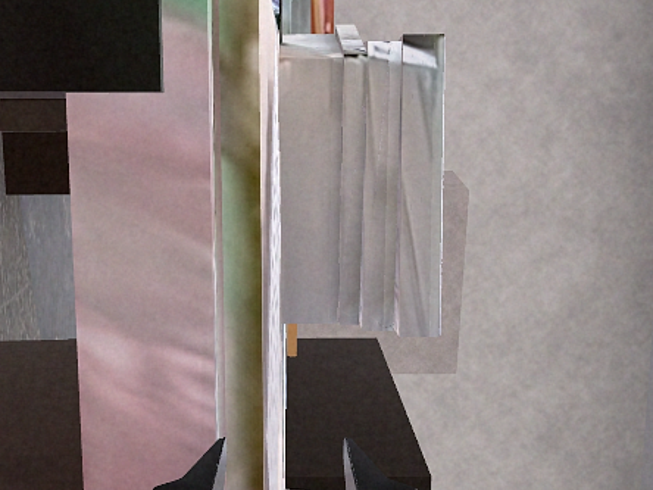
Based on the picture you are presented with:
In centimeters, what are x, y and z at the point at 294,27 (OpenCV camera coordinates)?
(-4.0, -27.4, 101.5)

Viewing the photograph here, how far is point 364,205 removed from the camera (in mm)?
538

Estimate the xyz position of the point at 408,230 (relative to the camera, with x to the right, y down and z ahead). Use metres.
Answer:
(0.052, -0.009, 0.516)

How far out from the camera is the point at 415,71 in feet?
1.666

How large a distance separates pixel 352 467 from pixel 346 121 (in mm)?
370

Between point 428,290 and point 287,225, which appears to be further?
point 287,225

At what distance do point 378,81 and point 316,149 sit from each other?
0.198ft

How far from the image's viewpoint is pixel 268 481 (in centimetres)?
20.9

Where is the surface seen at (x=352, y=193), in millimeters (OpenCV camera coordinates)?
(17, -35, 542)

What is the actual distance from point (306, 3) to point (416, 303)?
60.3 cm

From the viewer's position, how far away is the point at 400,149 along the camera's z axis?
1.691 feet

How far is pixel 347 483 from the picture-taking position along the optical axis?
186mm

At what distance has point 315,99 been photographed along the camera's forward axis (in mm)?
523

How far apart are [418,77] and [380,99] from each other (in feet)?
0.090

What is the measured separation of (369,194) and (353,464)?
1.186 feet

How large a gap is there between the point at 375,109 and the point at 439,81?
0.141 ft

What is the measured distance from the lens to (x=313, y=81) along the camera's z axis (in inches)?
20.44

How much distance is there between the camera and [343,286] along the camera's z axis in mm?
567

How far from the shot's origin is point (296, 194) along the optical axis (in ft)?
1.795

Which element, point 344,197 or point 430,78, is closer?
point 430,78
